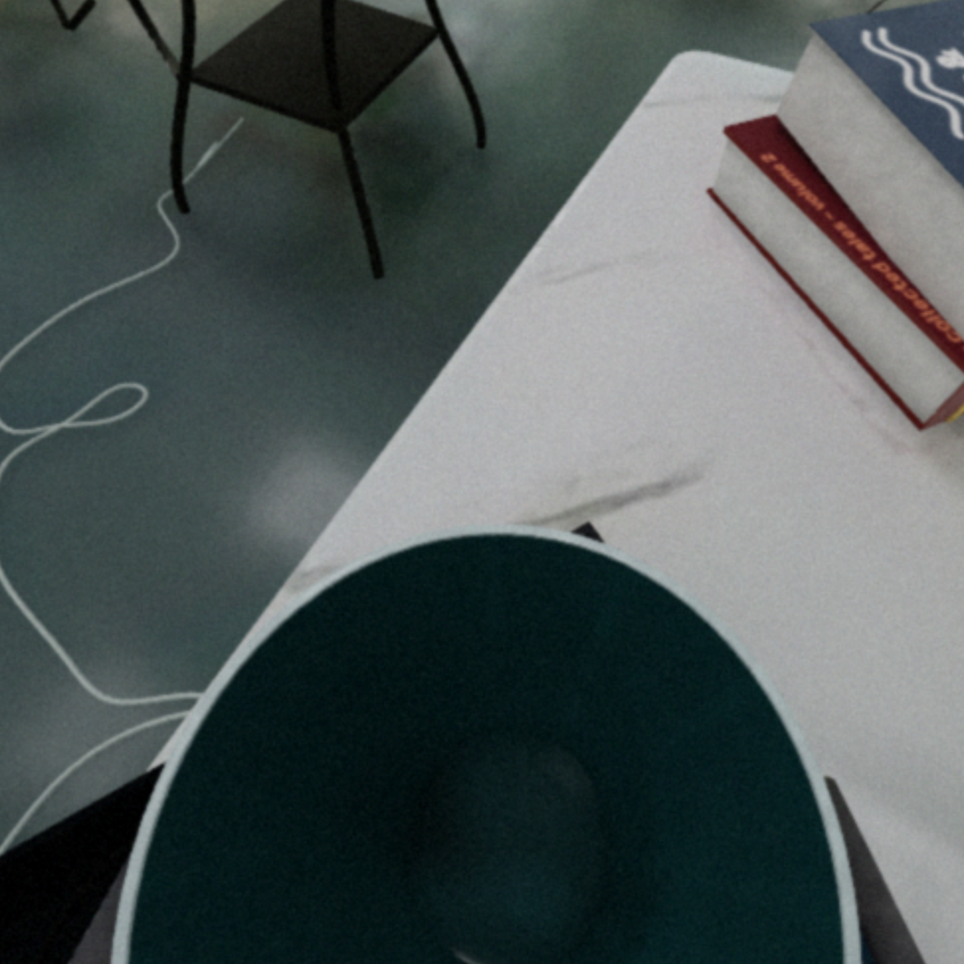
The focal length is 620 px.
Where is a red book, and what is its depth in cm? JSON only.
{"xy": [897, 341], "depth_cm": 27.3}
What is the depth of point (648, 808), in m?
0.14
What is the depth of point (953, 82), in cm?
27.6
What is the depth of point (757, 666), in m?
0.08
